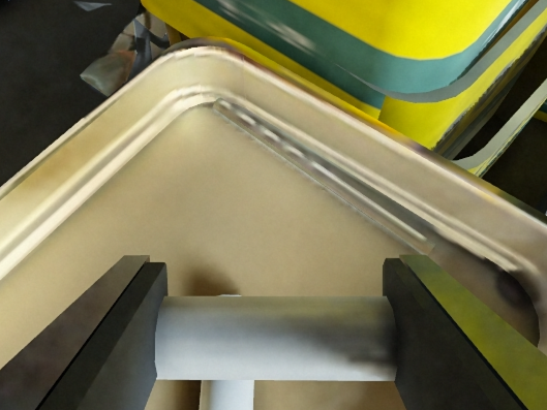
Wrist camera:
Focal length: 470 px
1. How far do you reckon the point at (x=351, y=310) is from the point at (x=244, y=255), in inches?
2.7
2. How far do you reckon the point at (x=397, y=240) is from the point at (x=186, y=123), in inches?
3.0
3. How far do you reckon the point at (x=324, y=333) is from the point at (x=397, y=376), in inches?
0.5
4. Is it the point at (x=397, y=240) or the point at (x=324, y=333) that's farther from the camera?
point at (x=397, y=240)
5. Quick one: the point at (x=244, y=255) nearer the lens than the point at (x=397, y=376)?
No.
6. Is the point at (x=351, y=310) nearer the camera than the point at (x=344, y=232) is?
Yes.
